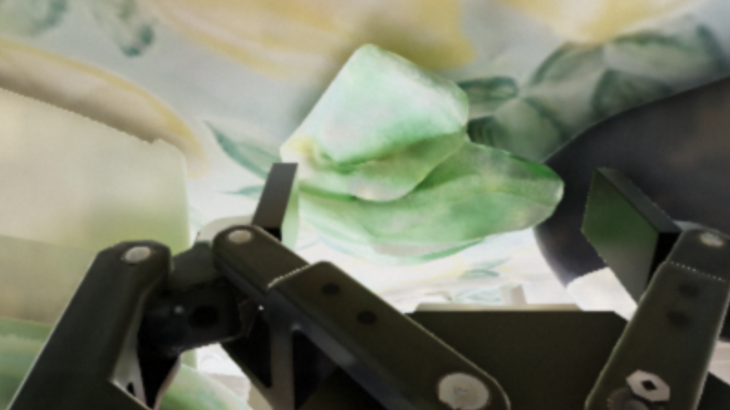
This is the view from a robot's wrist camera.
am I lined up on pixel column 500, row 152 to within 1.6 inches yes
From the wrist camera view, is pixel column 518, row 147 on the gripper's left side? no
